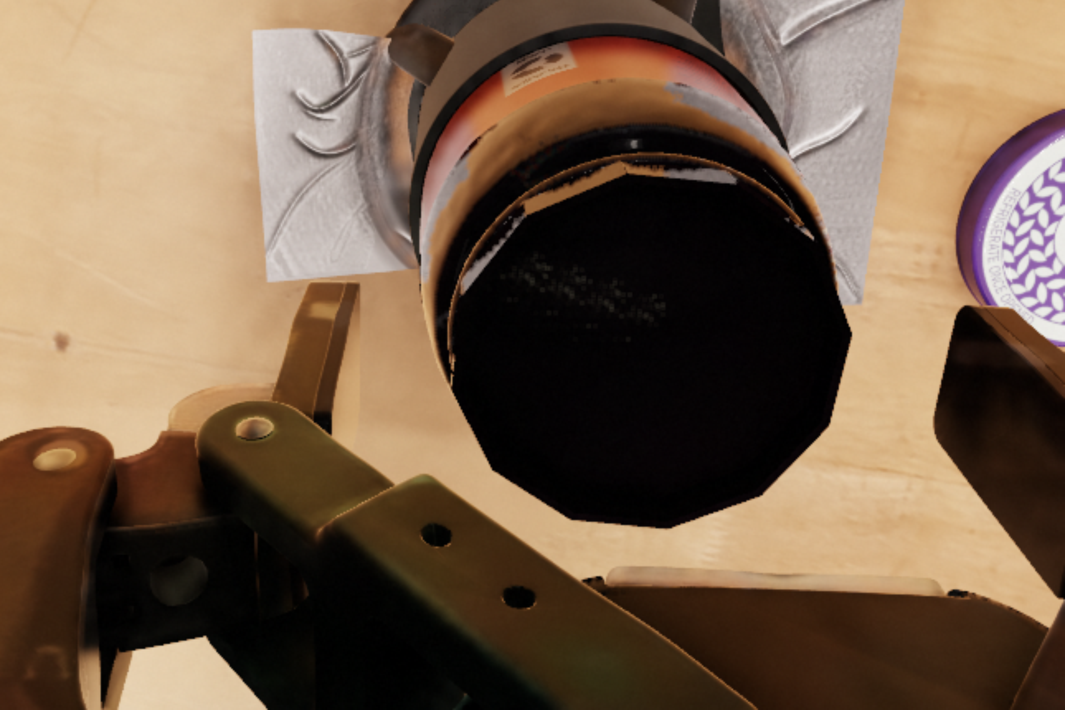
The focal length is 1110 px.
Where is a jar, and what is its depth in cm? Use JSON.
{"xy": [555, 233], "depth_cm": 16.8}
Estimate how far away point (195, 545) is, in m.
0.11
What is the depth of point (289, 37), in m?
0.29
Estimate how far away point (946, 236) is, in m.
0.30
